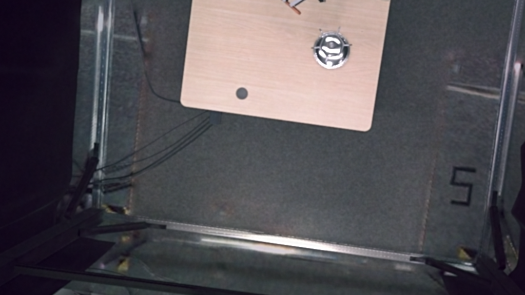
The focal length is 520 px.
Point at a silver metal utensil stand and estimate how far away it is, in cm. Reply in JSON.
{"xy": [326, 45], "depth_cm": 172.2}
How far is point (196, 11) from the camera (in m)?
2.12
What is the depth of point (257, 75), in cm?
213.6
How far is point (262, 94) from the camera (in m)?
2.14
